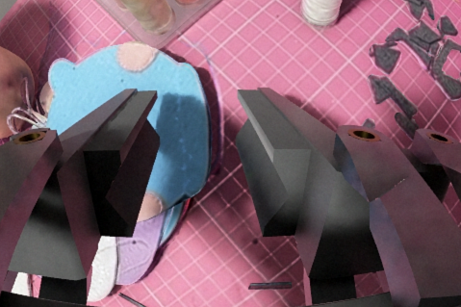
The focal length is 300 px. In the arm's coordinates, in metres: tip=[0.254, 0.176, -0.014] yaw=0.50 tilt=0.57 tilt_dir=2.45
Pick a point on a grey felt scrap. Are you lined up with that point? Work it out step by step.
Grey felt scrap: pixel (430, 41)
Spot straight below the gripper: (208, 127)
Offset right in the picture ≈ 0.118 m
Offset up in the picture ≈ 0.045 m
Picture right, in the arm's axes = (cos(yaw), sin(yaw)) = (cos(0.50), sin(0.50)) = (0.878, 0.479)
Picture up, in the arm's axes = (-sin(yaw), cos(yaw)) = (-0.479, 0.878)
Move = offset right · picture right + offset up · picture up = 0.118 · (0.878, 0.479) + 0.045 · (-0.479, 0.878) = (0.082, 0.096) m
Target = tip + move = (0.254, 0.176) + (0.082, 0.096) = (0.336, 0.272) m
Length of the move = √(0.082² + 0.096²) = 0.126 m
Lined up (within 0.02 m)? 0.126 ≥ 0.02, so no
